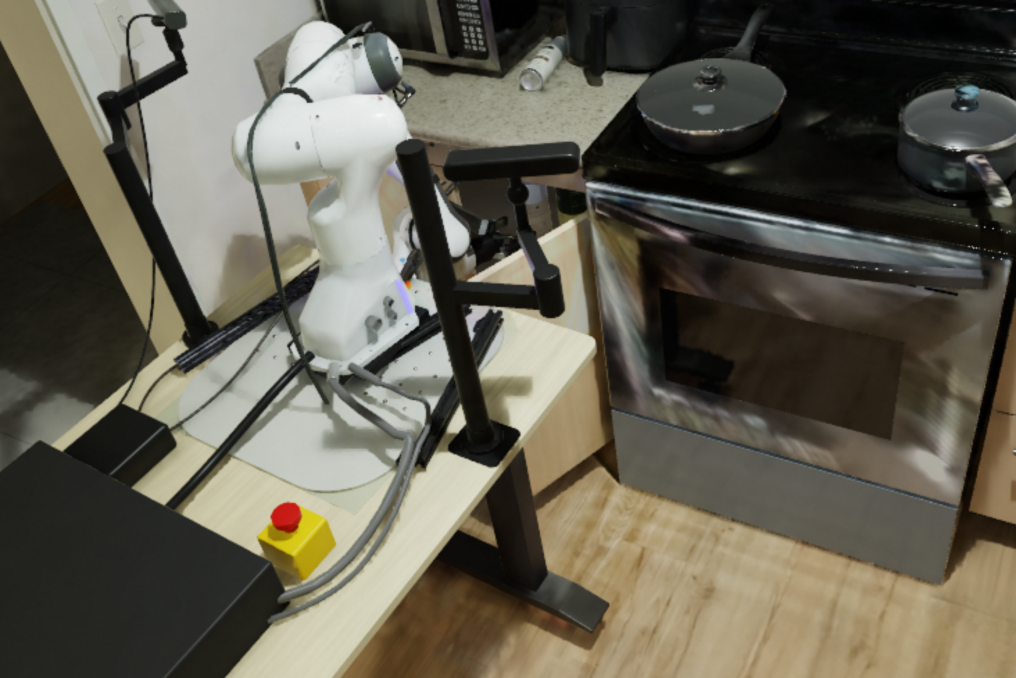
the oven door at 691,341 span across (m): 0.73
